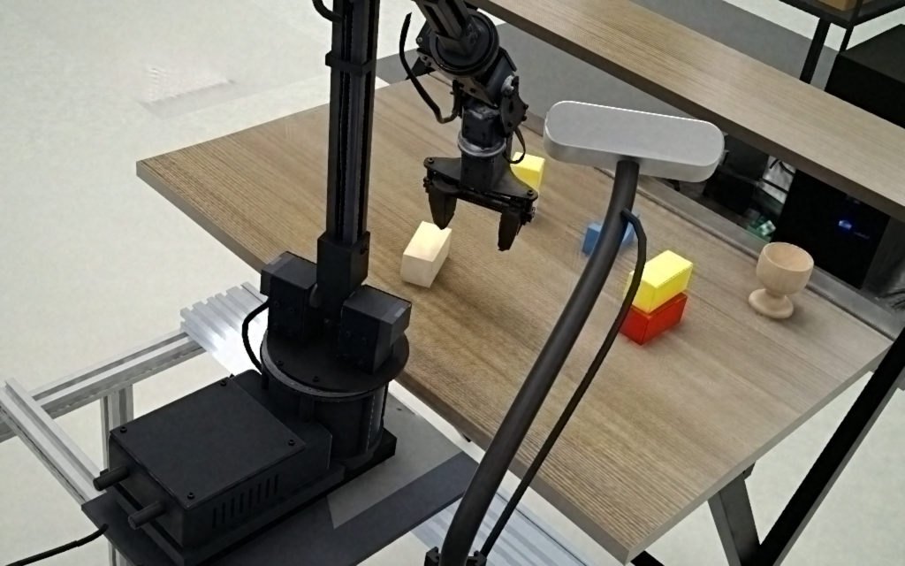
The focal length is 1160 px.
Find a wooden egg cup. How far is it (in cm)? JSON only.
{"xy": [794, 271], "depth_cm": 105.1}
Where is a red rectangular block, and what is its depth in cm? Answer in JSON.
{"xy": [641, 332], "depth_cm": 101.7}
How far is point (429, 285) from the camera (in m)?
1.052
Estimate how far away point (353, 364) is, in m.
0.781
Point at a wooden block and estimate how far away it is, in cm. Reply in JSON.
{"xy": [417, 257], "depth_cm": 103.8}
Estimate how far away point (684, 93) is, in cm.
115.6
